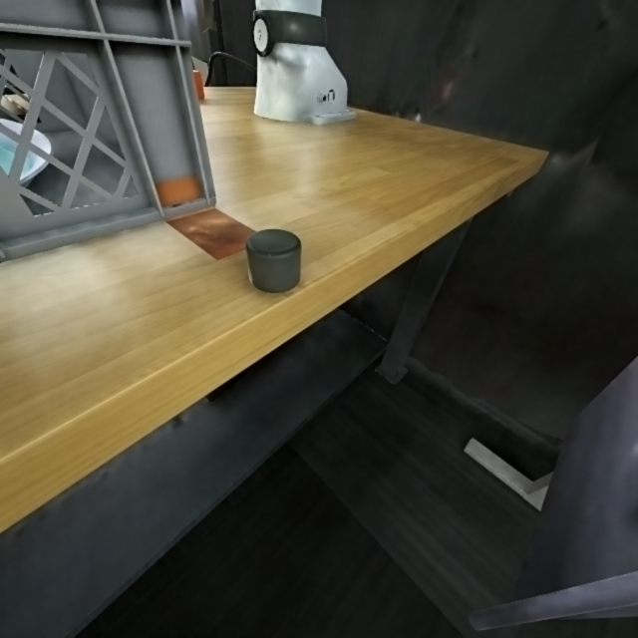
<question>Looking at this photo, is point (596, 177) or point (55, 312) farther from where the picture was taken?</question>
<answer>Point (596, 177).</answer>
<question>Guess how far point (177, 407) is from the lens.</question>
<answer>0.136 meters.</answer>
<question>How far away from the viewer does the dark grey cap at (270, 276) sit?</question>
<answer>0.146 meters.</answer>
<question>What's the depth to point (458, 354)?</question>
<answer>0.935 meters.</answer>
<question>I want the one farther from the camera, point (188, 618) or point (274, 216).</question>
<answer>Point (188, 618).</answer>
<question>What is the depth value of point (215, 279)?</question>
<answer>0.163 meters.</answer>
